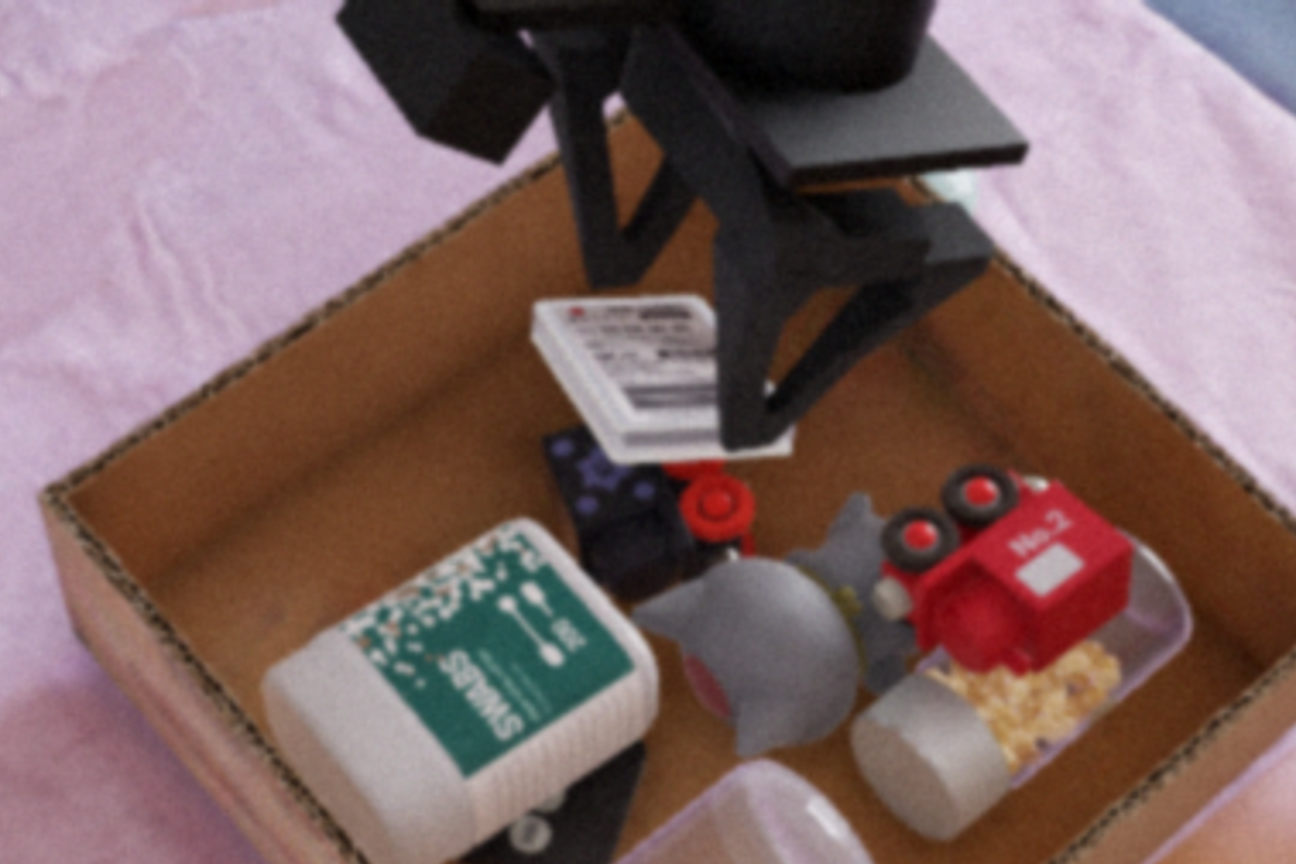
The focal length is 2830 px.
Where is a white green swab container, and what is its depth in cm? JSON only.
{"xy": [457, 656], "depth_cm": 71.2}
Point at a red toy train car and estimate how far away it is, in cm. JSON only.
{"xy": [1016, 612], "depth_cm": 71.5}
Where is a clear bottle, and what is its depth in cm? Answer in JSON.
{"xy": [1040, 721], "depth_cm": 73.1}
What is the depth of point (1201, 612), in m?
0.79
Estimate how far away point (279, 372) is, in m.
0.75
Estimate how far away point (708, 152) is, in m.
0.62
